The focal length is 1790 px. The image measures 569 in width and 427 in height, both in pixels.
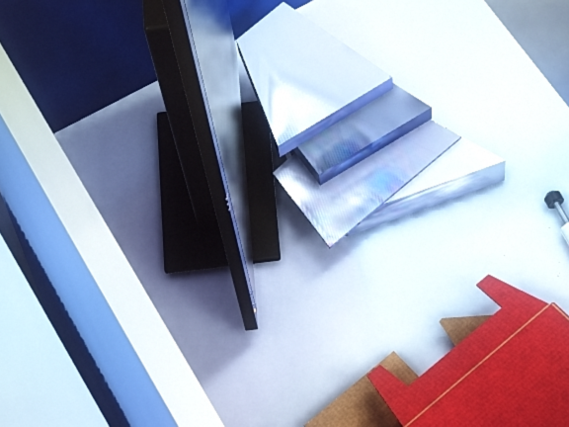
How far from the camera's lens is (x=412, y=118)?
197.6 centimetres

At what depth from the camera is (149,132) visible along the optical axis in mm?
2085

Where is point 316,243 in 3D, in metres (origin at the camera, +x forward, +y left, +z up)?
(1.994, -0.036, -0.034)

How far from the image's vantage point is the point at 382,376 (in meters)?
1.852

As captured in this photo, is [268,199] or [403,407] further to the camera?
[268,199]

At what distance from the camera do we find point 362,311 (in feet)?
6.392

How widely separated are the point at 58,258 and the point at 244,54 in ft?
1.188

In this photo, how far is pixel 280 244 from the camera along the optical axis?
1.998 m

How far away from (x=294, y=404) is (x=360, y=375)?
77 millimetres

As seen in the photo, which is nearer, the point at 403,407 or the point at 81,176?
the point at 403,407

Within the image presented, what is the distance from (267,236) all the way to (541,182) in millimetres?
315

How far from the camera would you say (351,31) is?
6.991ft

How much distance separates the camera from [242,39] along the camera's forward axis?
2017 mm

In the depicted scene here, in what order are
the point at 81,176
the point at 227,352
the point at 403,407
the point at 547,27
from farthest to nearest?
the point at 547,27
the point at 81,176
the point at 227,352
the point at 403,407

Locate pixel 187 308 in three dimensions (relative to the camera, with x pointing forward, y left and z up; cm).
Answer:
(196.9, 10.7, -10.5)

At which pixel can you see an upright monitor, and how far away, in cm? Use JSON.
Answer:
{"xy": [200, 66], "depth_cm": 151.1}

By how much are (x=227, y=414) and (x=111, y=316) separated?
1.237ft

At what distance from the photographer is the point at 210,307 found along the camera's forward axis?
196.7 centimetres
